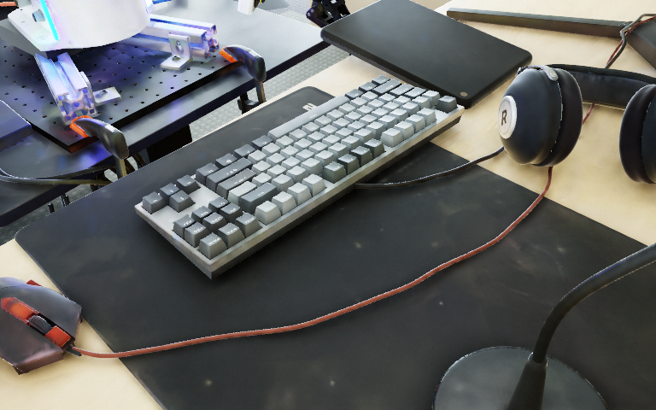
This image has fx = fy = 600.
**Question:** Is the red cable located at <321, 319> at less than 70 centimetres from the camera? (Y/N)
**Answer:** Y

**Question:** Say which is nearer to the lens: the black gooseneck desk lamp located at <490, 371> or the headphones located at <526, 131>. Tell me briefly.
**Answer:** I'd say the black gooseneck desk lamp.

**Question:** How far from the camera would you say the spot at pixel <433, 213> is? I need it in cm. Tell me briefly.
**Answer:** I'd say 59.1 centimetres.

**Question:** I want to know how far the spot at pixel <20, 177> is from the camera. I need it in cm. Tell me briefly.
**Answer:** Around 71.5 centimetres.

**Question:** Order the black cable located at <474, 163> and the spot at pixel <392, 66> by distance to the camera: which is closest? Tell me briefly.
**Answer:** The black cable located at <474, 163> sits closer.

